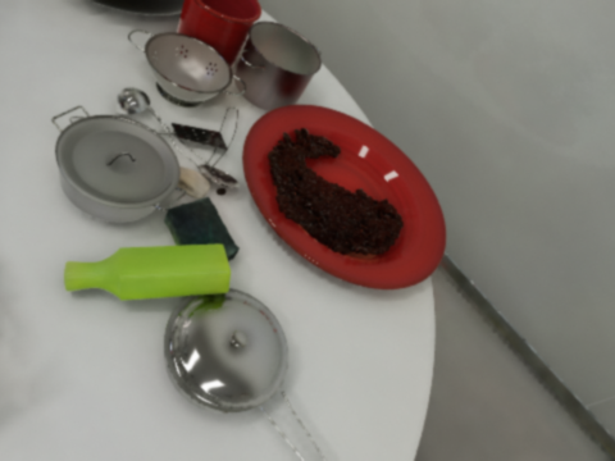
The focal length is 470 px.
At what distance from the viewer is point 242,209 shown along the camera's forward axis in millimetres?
476

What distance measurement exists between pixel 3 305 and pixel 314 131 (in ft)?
1.265

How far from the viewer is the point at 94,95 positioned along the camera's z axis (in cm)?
47.1

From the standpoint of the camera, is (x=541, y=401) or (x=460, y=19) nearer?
(x=460, y=19)

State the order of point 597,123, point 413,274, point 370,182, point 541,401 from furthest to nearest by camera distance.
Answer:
point 541,401 → point 597,123 → point 370,182 → point 413,274

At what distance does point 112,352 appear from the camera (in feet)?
1.109

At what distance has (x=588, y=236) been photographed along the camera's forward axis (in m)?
0.692

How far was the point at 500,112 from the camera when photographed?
0.706m

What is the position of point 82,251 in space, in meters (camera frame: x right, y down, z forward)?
(-0.181, 0.017, 0.371)

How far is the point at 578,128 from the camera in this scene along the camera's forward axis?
2.136 feet

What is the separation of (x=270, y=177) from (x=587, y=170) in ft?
1.480

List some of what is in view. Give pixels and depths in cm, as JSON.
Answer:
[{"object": "silver bowl-shaped container", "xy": [168, 65], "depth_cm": 53.2}, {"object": "silver cylindrical container", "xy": [272, 45], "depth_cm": 60.5}, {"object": "silver pan", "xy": [180, 388], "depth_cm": 33.2}, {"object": "green bottle", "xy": [109, 275], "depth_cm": 33.9}]

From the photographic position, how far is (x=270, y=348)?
0.362 meters

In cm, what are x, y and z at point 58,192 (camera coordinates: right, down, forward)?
(-21.1, -3.2, 39.0)

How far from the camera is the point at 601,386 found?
760 mm

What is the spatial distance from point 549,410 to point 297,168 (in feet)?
2.150

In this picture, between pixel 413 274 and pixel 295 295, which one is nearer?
pixel 295 295

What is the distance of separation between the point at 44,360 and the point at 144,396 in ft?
0.236
